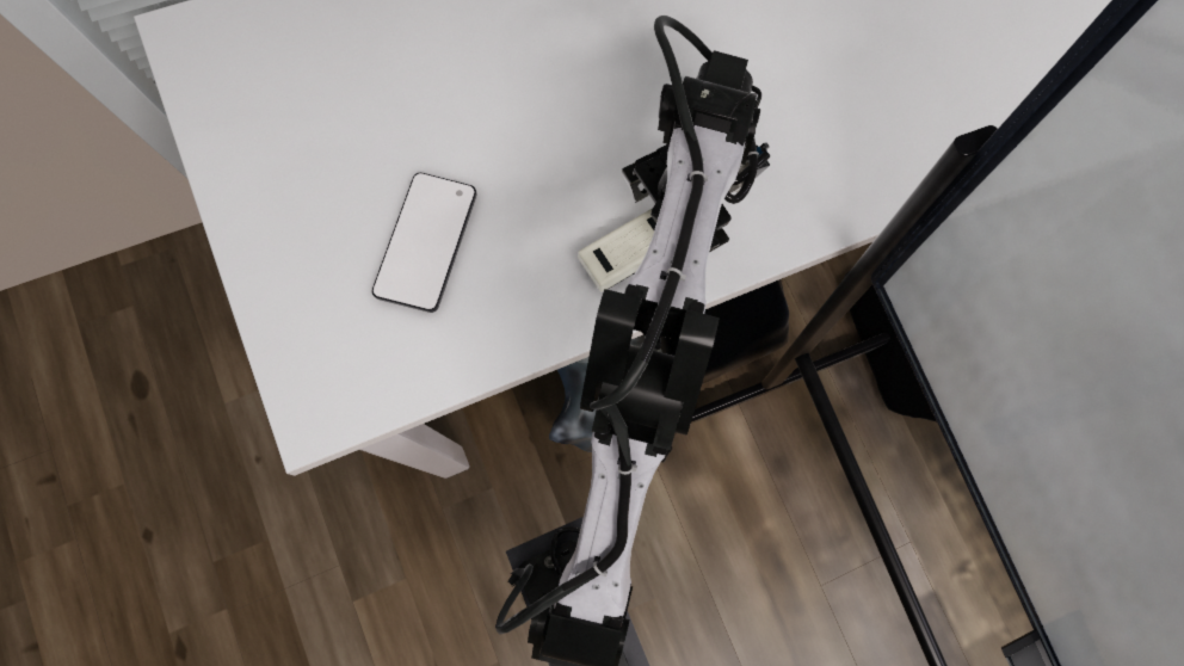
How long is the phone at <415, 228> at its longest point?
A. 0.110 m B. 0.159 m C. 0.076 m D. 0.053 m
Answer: B
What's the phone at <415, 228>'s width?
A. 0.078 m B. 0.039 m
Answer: A
